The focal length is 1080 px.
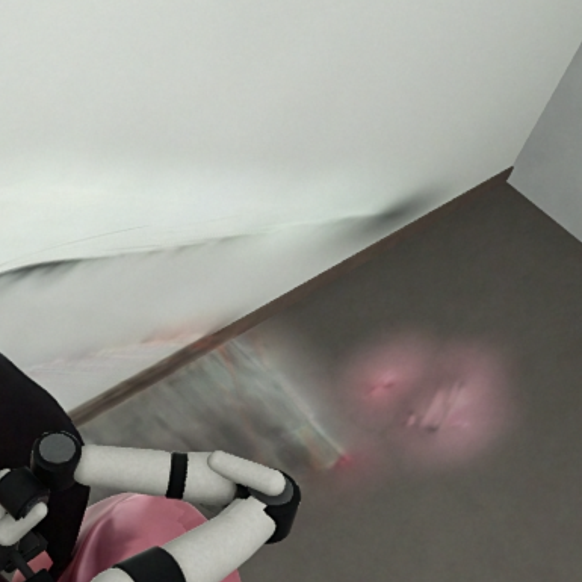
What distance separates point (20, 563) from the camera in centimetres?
142.1

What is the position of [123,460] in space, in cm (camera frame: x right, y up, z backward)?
(-22.1, -22.3, -141.6)

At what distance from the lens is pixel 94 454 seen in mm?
1413

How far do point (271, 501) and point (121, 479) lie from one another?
0.199 metres

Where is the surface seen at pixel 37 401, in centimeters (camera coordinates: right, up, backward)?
(-39.2, -17.1, -166.4)

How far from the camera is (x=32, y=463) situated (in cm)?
140.2

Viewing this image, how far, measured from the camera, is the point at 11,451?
1.683 meters

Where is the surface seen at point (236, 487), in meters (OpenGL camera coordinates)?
(-0.072, -0.261, -1.424)

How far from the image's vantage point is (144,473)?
1.416 m

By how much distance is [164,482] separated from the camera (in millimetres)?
1421

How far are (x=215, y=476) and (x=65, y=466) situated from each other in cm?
19.6

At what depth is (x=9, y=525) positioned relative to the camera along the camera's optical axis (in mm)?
1392

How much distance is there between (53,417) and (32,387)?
60 mm

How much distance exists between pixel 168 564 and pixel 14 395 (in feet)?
1.719

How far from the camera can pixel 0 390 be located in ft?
5.528

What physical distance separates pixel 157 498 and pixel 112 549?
0.387 ft

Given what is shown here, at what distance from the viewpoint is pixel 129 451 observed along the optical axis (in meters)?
1.430
